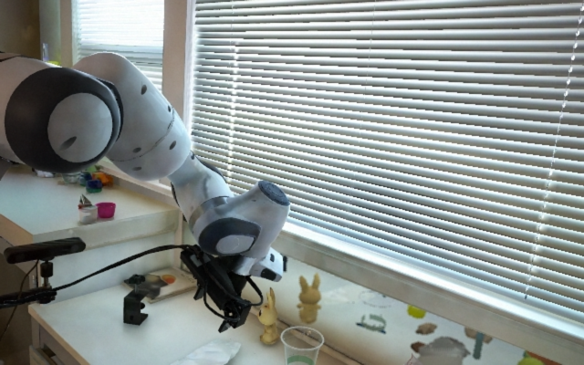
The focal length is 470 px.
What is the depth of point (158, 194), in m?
1.62
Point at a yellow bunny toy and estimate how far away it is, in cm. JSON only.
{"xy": [268, 314], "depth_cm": 116.4}
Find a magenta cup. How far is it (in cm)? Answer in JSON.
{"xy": [104, 208], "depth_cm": 136.8}
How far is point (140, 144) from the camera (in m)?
0.58
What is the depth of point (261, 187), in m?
0.83
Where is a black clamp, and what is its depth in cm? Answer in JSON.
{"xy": [131, 317], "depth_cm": 125.7}
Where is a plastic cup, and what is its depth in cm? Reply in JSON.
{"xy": [296, 341], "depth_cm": 106.7}
